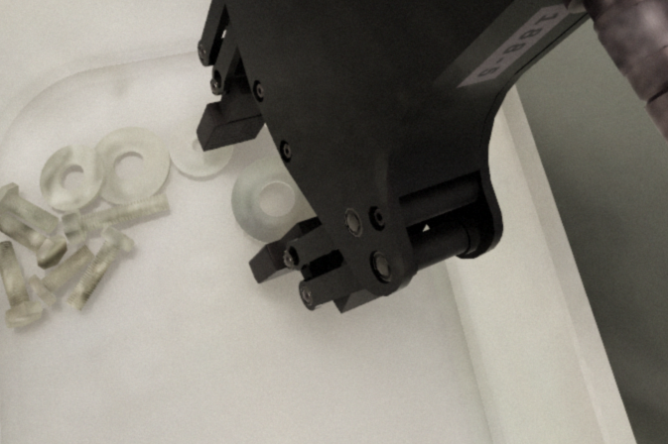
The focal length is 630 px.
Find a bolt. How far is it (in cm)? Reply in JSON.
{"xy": [76, 235], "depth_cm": 19.1}
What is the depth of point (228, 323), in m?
0.191
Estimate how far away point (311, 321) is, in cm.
19.1
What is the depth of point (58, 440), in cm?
18.1
